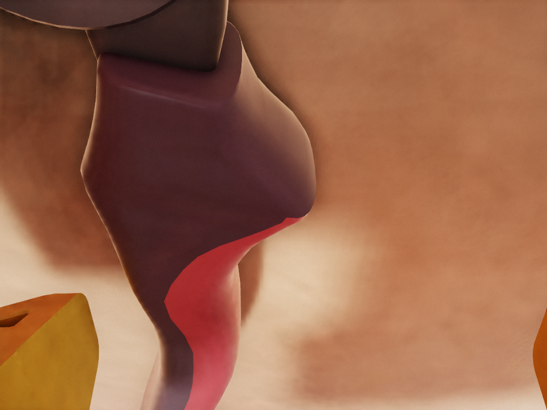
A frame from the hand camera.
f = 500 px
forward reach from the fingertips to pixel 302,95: 0.6 cm.
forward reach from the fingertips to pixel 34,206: 1.1 cm.
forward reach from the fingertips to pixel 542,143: 0.9 cm.
